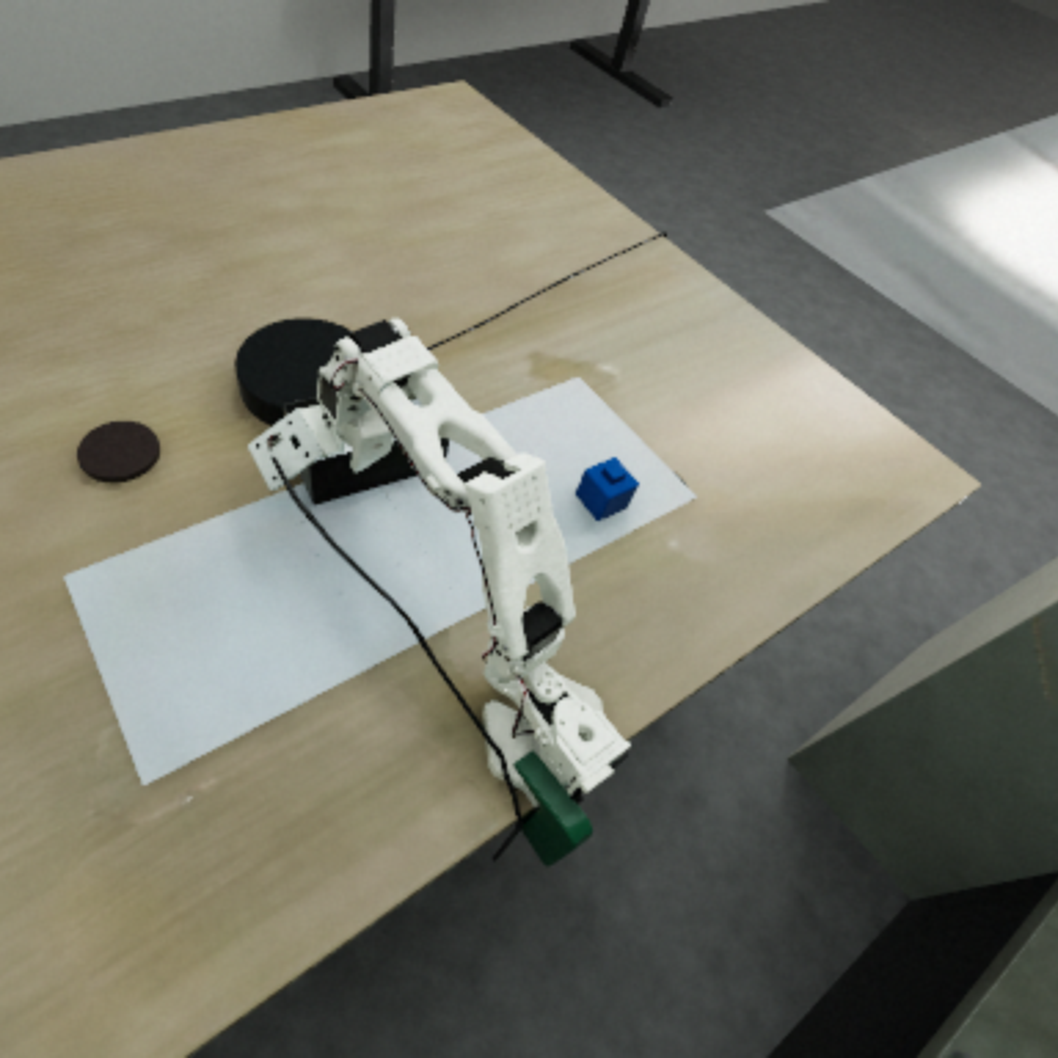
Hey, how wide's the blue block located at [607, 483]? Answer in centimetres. 5.8 centimetres.
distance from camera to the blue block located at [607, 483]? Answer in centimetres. 68.4 centimetres.
